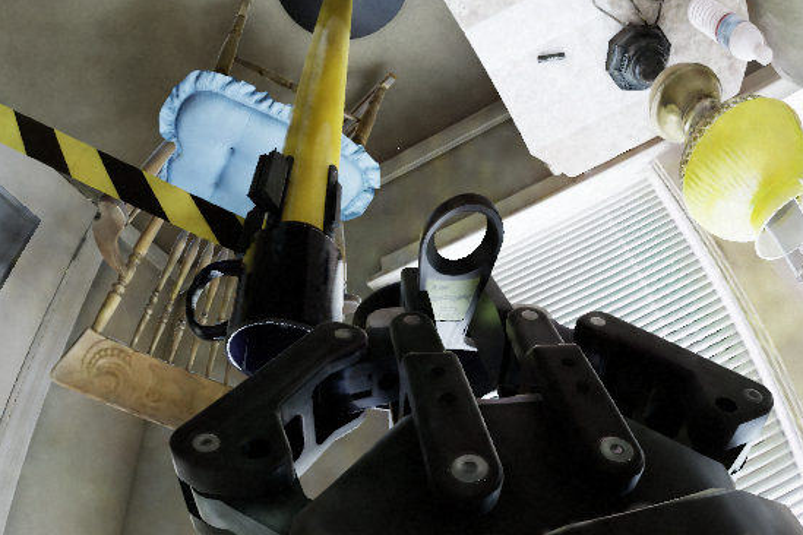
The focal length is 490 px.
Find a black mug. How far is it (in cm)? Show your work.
Location: (312, 268)
Edges: (197, 337), (340, 251)
Size in the image = √((340 − 197)² + (337 − 251)²) = 167 px
True size ≈ 12.6 cm
Distance = focal length × true size ÷ size in the image = 490 × 12.6 ÷ 167 = 37.0 cm
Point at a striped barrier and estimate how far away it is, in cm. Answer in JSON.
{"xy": [204, 218], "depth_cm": 43.5}
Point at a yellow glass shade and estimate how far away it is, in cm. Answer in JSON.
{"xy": [773, 162], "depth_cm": 39.1}
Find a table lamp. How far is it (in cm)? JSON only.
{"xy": [670, 95], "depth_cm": 56.8}
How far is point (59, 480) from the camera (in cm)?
108.0
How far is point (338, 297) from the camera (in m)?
0.35
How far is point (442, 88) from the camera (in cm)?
137.8
